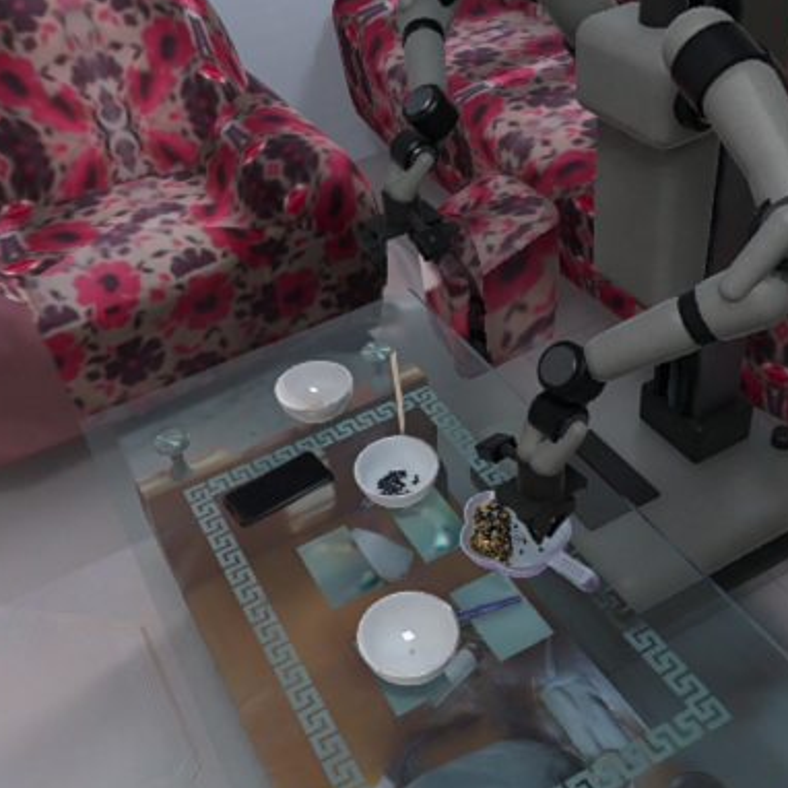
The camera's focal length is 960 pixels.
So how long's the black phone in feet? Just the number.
0.5
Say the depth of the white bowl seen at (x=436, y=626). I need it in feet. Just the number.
3.9
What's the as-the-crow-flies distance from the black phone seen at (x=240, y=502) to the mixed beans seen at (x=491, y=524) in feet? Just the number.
1.2
